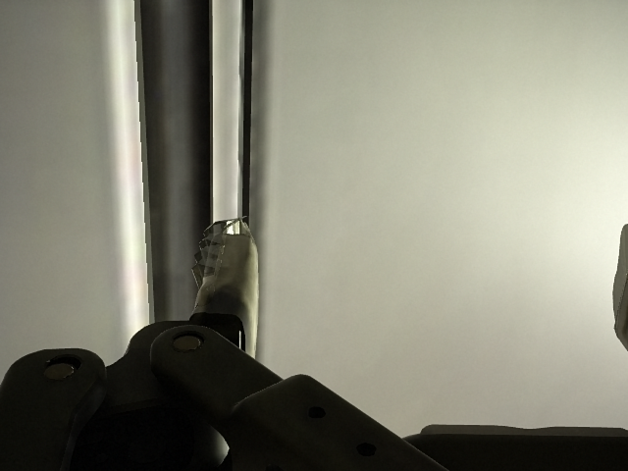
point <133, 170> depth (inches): 7.4
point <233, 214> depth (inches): 8.3
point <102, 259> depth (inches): 7.6
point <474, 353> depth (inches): 11.7
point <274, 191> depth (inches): 8.4
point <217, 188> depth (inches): 8.0
